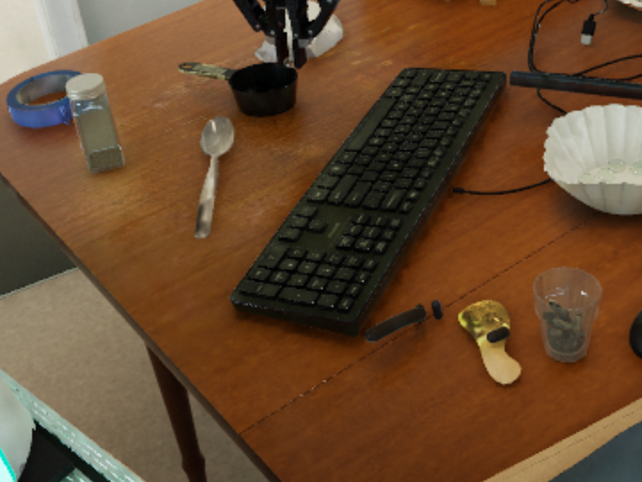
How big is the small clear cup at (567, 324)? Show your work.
True span ≈ 7.5 cm
Opposite edges: (567, 268), (567, 361)
Span in pixels = 361 - 268 = 93 px
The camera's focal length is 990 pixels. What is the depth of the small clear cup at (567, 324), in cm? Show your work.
Distance from the camera = focal length · true span / span in pixels = 990 · 7.5 / 93 = 79.8 cm
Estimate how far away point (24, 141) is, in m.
1.23
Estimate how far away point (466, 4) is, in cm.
137.9
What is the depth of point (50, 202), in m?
1.11
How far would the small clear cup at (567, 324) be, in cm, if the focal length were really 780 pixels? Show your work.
Distance from the camera = focal length · true span / span in pixels = 780 · 7.5 / 93 = 62.9 cm
